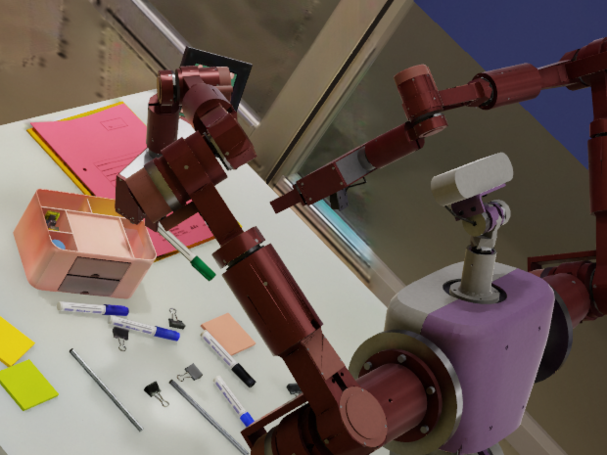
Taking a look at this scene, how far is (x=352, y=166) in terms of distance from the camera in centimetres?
256.3

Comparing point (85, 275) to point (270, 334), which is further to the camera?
point (85, 275)

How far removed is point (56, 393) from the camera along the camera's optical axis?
2.51 metres

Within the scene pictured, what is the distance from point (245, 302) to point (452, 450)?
45.7cm

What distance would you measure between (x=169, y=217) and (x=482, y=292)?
20.06 inches

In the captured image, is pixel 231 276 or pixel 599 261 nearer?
pixel 231 276

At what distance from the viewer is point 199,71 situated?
92.90 inches

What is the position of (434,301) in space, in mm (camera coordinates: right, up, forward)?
(181, -103, 2268)

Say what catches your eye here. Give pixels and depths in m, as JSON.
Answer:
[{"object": "yellow folder", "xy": [44, 142], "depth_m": 2.942}, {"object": "grey pencil", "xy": [133, 421], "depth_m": 2.551}, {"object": "pink organizer", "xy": [115, 243], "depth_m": 2.707}]

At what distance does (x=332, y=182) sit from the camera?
2542mm

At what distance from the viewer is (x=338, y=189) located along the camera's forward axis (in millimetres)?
2541

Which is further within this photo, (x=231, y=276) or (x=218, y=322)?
(x=218, y=322)

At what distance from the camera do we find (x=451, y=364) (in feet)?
7.25

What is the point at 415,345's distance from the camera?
86.29 inches

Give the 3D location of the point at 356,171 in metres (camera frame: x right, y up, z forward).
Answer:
(0.084, 0.087, 2.566)

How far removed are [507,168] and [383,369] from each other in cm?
35.5

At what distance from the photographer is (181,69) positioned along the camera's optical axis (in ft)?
7.72

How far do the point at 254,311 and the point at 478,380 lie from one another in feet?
1.27
